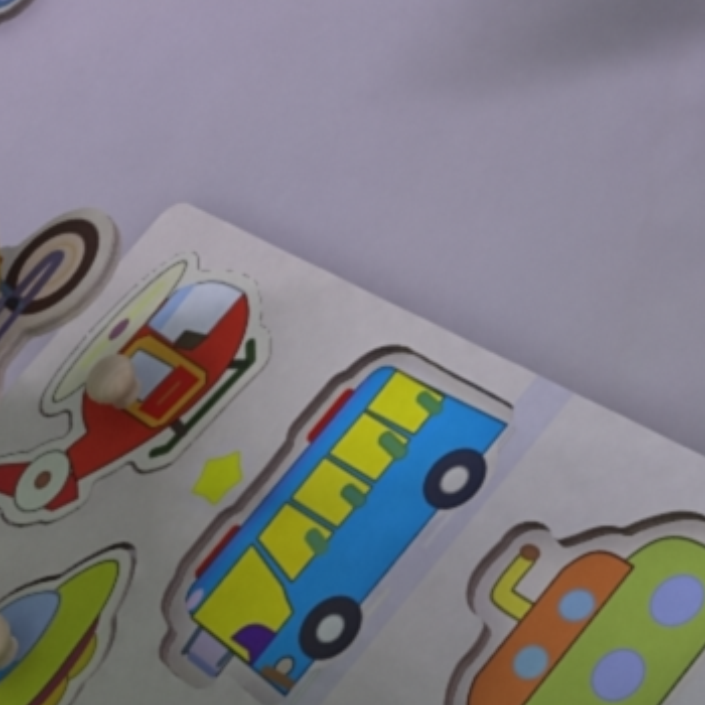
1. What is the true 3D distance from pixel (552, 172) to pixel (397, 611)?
11.3 cm.
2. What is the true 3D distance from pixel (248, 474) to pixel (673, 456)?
9.9 cm.
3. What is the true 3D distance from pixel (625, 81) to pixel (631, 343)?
7.5 cm.
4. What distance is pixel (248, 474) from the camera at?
39.1 cm.
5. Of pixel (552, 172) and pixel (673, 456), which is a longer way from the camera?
Pixel (552, 172).
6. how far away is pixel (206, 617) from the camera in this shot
37.7 cm.
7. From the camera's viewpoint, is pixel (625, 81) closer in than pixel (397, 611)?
Nope.
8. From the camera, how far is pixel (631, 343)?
36.4 cm.
